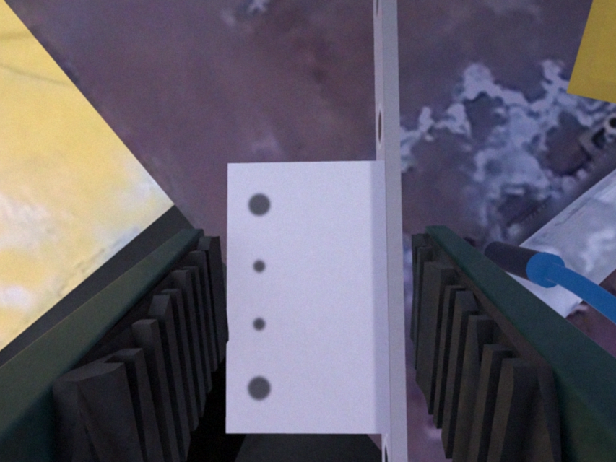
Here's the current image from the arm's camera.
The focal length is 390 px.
Which of pixel (333, 306) and pixel (58, 365) is at the greater distance from the camera?
A. pixel (58, 365)
B. pixel (333, 306)
B
How far are pixel (383, 429) and pixel (333, 306) from each other?
A. 1.9 inches
B. 1.0 inches
B
How far into the scene is pixel (383, 429), counting from the camera?
A. 6.6 inches
B. 3.1 inches
B
Depth to pixel (500, 356), please.
A. 0.4 inches
B. 1.5 inches
C. 0.7 inches
B
